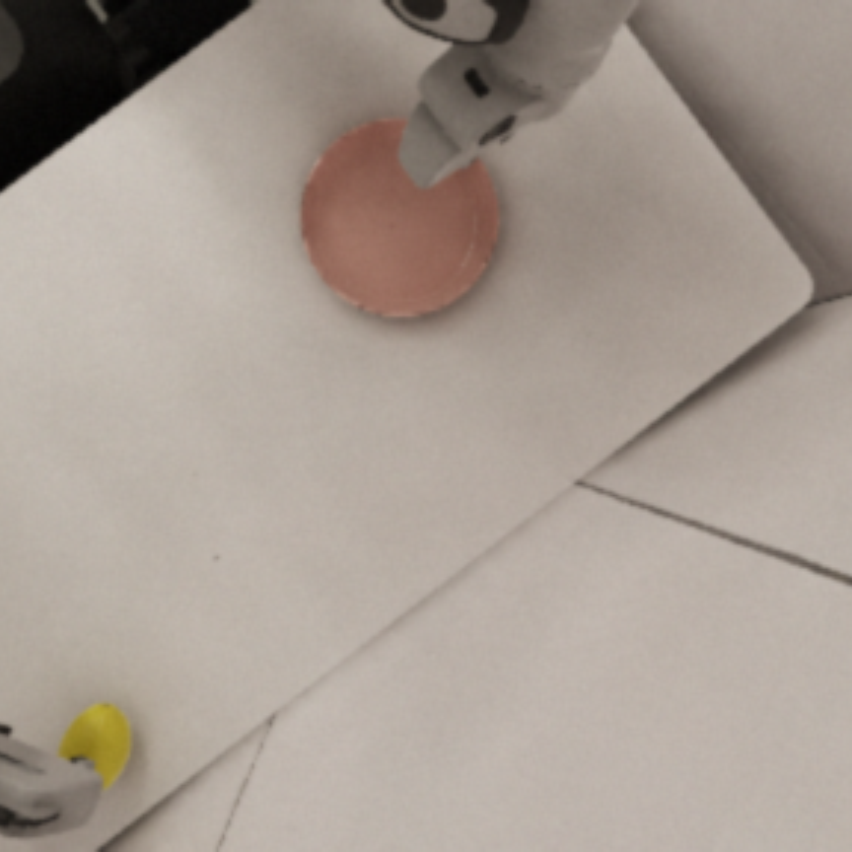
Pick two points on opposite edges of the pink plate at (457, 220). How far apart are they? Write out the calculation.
True span ≈ 19.5 cm
Opposite edges: (310, 174), (484, 268)
Apparent span = sqrt((484 - 310)^2 + (268 - 174)^2) = 198 px
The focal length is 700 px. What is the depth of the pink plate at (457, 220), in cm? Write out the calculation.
Distance from the camera = focal length * true span / apparent span = 700 * 19.5 / 198 = 68.9 cm
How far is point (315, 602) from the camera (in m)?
0.720
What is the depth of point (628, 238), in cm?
72.7
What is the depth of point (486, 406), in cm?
72.4
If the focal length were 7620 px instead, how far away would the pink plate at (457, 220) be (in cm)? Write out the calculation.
Distance from the camera = focal length * true span / apparent span = 7620 * 19.5 / 198 = 750.5 cm
